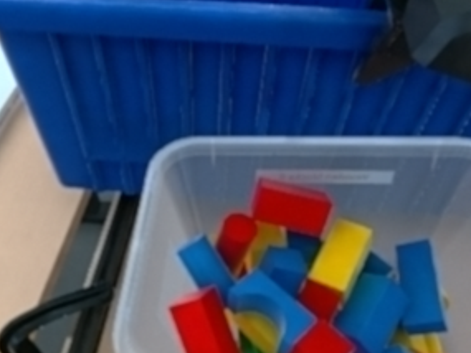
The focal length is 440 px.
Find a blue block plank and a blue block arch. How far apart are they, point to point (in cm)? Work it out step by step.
Blue block plank: at (420, 276), depth ~ 34.2 cm
Blue block arch: at (258, 294), depth ~ 30.1 cm
Offset in the image plane ~ 13.0 cm
Depth offset = 34.2 - 30.1 = 4.1 cm
Straight-line distance = sqrt(offset in the image plane**2 + depth offset**2) = sqrt(13.0**2 + 4.1**2) = 13.6 cm
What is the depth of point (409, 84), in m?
0.318
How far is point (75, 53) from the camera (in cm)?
31.9
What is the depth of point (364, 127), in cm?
35.3
